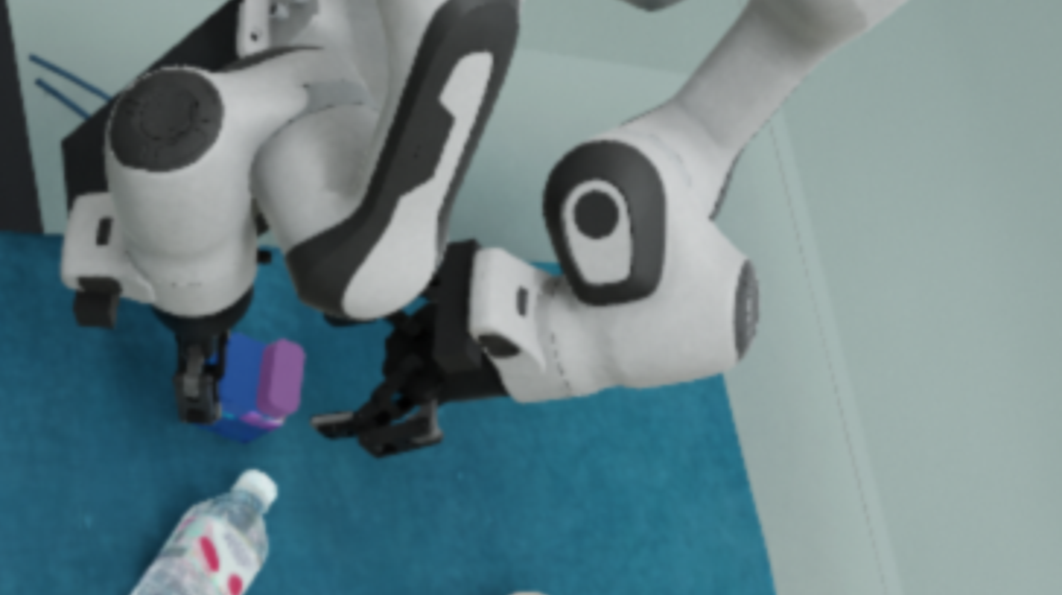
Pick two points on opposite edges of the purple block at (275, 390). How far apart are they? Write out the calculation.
Real size ≈ 7.0 cm
Opposite edges: (263, 428), (292, 344)
Size in the image = √((292 − 263)² + (428 − 344)²) = 89 px
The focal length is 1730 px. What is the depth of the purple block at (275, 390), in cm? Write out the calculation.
Depth = focal length × real size ÷ size in the image = 1730 × 7.0 ÷ 89 = 136.1 cm
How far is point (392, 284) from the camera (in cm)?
104.7
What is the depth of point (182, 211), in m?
1.042
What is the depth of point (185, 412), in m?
1.248
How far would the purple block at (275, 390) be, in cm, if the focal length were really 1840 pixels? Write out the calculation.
Depth = focal length × real size ÷ size in the image = 1840 × 7.0 ÷ 89 = 144.7 cm
